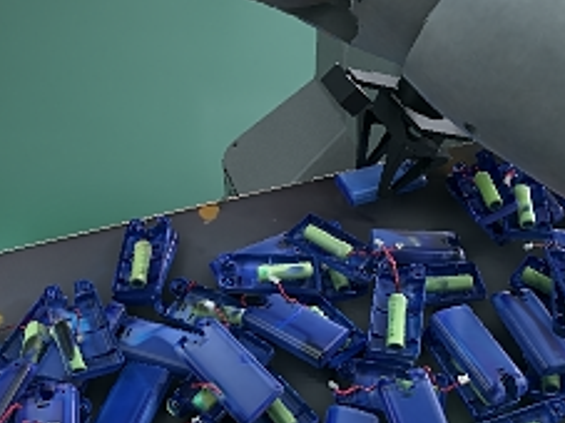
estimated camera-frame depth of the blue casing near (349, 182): 0.705 metres
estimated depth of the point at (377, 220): 0.706 metres
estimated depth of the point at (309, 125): 1.245 metres
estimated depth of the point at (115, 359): 0.556 metres
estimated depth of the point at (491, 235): 0.667 metres
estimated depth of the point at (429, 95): 0.369 metres
